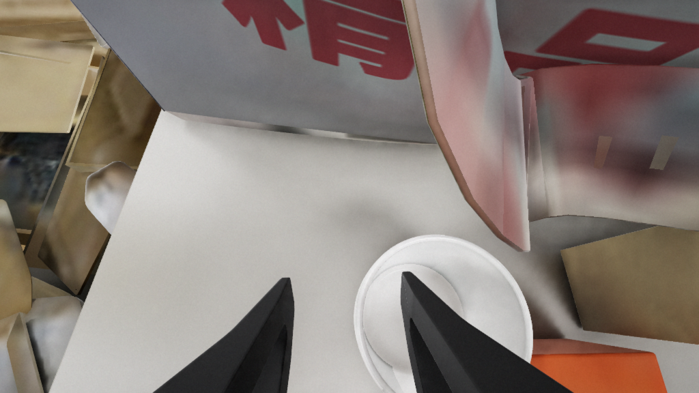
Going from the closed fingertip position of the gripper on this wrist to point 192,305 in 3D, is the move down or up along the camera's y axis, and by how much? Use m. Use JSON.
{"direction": "down", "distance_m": 0.025}

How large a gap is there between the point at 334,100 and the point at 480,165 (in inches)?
3.70

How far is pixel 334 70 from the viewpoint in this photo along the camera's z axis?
0.307 feet

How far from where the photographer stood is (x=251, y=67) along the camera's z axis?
0.367ft

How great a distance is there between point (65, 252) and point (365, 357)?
73.8 centimetres

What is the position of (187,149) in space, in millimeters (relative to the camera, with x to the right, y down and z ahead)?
(-101, -29, 191)

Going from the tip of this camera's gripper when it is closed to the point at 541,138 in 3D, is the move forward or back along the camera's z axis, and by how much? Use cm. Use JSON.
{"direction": "back", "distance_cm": 4.6}

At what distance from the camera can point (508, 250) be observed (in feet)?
0.559

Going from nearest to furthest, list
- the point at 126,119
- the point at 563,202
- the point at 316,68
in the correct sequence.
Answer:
the point at 563,202
the point at 316,68
the point at 126,119

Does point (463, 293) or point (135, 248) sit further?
point (135, 248)

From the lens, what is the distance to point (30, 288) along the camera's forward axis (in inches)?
19.53

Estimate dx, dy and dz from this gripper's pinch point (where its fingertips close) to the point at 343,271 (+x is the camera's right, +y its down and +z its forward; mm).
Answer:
(-3, 9, 60)

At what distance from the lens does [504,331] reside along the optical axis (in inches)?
4.54

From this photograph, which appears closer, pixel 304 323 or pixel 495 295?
pixel 495 295

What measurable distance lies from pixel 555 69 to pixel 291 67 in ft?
0.244

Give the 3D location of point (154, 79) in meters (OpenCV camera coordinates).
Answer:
(-0.098, -0.059, 0.155)

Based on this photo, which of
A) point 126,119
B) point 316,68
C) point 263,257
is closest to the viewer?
point 316,68

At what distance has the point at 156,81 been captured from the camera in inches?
6.15

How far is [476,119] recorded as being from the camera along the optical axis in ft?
0.112

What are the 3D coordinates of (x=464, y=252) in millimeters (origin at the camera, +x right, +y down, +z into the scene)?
(44, 21, 117)

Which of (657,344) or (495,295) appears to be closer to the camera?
(495,295)

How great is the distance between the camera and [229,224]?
0.176 metres

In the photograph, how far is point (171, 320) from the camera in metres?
0.159

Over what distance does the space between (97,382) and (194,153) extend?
127 mm

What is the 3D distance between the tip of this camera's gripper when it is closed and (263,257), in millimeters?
78

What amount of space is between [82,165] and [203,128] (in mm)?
607

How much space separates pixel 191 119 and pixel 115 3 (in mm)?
93
